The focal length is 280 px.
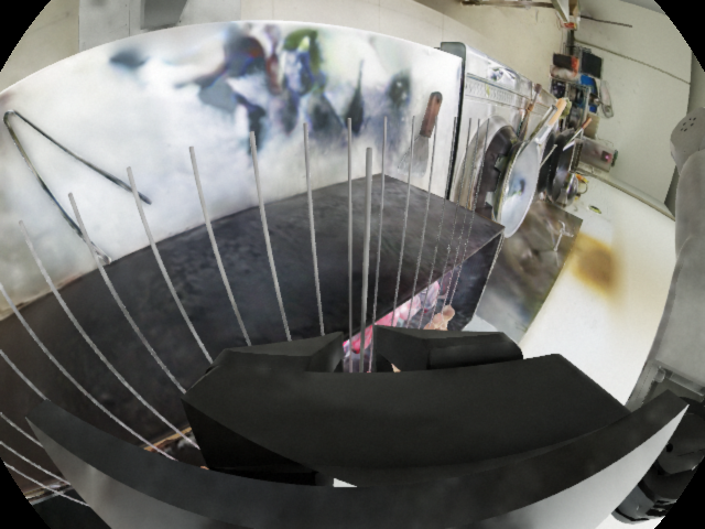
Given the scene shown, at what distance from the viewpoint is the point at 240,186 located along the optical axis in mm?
341

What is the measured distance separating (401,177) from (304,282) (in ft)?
1.264

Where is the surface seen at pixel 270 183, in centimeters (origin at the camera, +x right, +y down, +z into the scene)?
(-11.6, -11.4, 36.8)

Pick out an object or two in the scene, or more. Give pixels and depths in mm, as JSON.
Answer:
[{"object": "meat skewer", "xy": [367, 164], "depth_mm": 64}]

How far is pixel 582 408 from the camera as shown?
0.026 meters

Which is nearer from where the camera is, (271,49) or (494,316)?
(271,49)

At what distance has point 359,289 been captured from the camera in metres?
0.239

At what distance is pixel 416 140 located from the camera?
0.508 m

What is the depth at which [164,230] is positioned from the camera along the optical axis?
0.294 meters

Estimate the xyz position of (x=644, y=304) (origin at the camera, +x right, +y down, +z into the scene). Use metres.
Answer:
(1.605, 0.221, 0.893)

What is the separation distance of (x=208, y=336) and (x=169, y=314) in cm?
5.2

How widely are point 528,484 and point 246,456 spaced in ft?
0.119

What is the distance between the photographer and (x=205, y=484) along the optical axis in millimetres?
18

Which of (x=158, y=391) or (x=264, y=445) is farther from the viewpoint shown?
(x=158, y=391)

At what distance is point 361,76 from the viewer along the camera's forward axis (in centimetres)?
36.9

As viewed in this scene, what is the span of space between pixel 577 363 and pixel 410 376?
42.91 inches

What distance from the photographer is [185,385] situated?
15.2 centimetres

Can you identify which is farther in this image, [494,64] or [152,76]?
[494,64]
